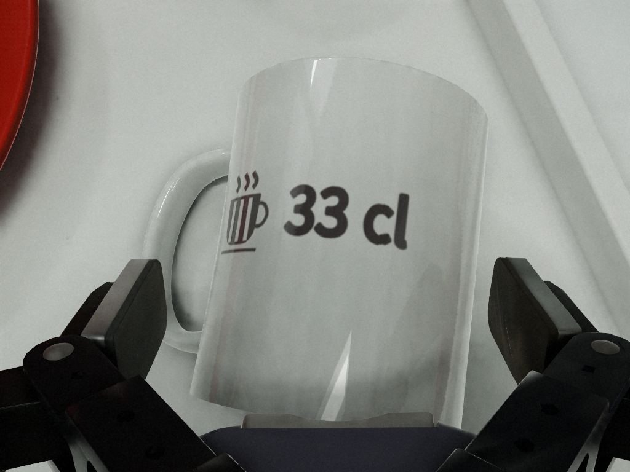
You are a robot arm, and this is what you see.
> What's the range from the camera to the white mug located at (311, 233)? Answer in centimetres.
14.9 cm
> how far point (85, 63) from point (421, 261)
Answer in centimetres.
17.3 cm
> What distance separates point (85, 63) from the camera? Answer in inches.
9.6 in
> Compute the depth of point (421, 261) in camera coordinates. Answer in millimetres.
150 mm
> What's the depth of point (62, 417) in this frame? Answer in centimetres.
9.2 cm
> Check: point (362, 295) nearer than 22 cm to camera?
yes
